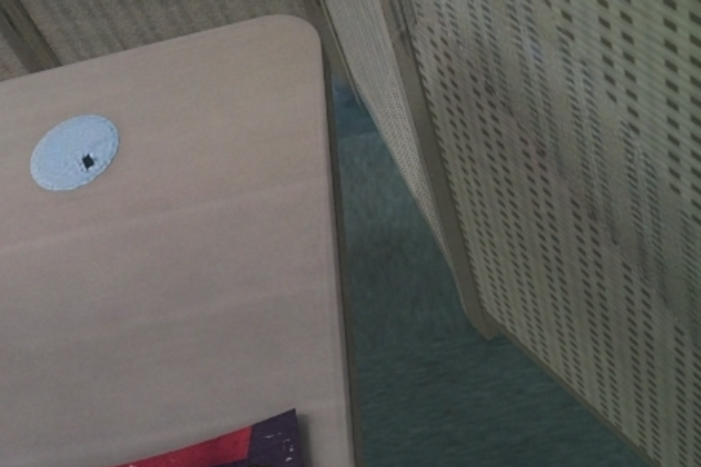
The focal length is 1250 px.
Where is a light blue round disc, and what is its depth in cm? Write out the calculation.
Location: (94, 148)
Edge pixels: (41, 186), (107, 120)
Size in pixels = √((107 − 41)² + (186 − 120)²) = 93 px
Actual size ≈ 7.3 cm
Depth = focal length × actual size / size in pixels = 1250 × 7.3 / 93 = 98.1 cm
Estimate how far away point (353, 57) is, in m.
1.731
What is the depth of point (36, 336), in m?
0.872
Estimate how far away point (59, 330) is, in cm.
86.9
